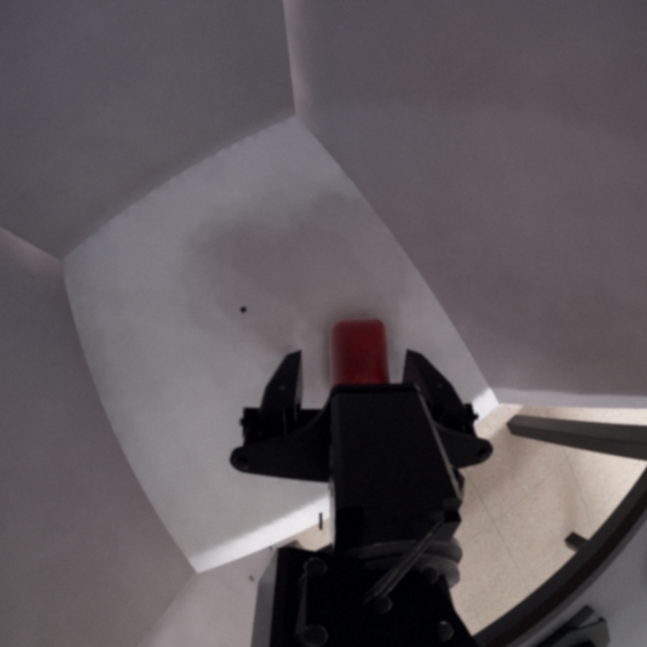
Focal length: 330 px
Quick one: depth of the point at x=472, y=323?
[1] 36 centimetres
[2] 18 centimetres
2
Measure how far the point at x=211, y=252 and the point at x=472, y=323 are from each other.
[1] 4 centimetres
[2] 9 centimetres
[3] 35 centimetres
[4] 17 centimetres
4
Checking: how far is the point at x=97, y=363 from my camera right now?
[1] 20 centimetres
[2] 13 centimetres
1
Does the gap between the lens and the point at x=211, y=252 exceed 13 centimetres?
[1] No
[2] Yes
2
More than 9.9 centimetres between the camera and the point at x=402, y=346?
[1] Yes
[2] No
1
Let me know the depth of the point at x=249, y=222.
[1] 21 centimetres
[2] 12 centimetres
1
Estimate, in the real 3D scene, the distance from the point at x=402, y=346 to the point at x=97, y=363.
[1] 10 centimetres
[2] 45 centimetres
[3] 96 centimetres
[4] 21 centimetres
4
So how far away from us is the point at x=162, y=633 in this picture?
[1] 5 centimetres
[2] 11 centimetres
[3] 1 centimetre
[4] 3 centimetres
2
